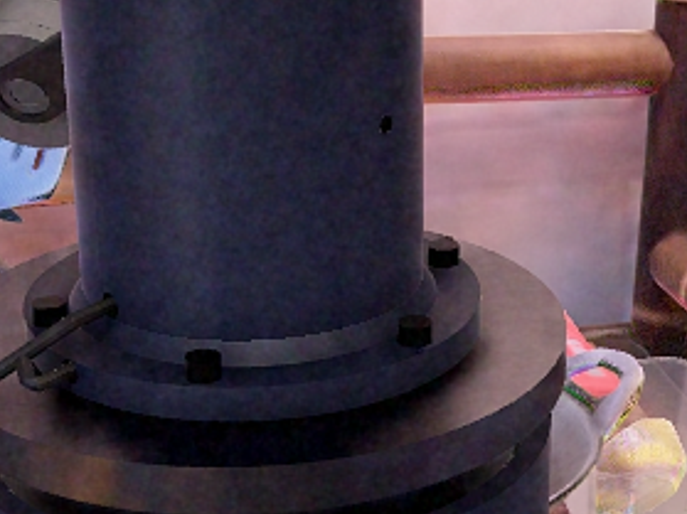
In camera coordinates, the point at [259, 311] has a depth of 49cm.
Measured from the camera, the point at [540, 505] is 54cm away.
Looking at the point at [57, 271] and the point at [217, 104], the one further back is the point at [57, 271].
The distance between the lens and the point at [188, 183] is 48cm.
Relative to the camera, the point at [48, 414] sits at a depth of 49cm.
Along the camera's viewing axis, the point at [249, 498] is 47cm out.
